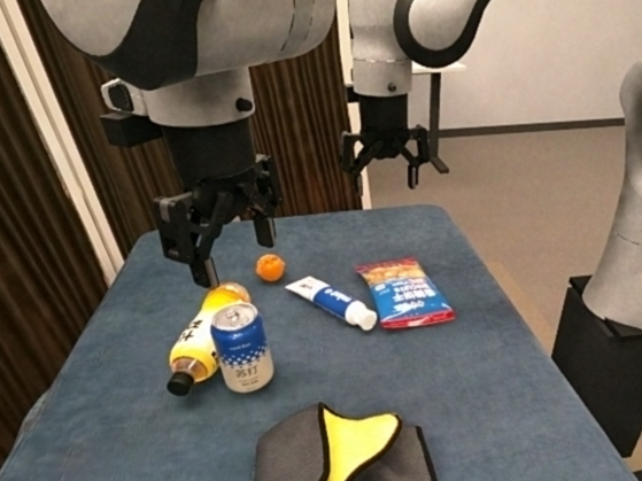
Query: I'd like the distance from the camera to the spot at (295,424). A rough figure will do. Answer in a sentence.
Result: Its depth is about 51 centimetres.
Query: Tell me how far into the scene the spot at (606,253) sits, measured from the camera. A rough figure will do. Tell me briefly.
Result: Close to 63 centimetres.
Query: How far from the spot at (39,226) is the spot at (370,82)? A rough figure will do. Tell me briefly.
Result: Roughly 77 centimetres in a straight line.
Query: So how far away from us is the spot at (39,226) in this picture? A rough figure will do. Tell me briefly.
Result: 103 centimetres.
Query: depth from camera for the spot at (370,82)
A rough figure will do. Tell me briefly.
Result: Looks like 64 centimetres.
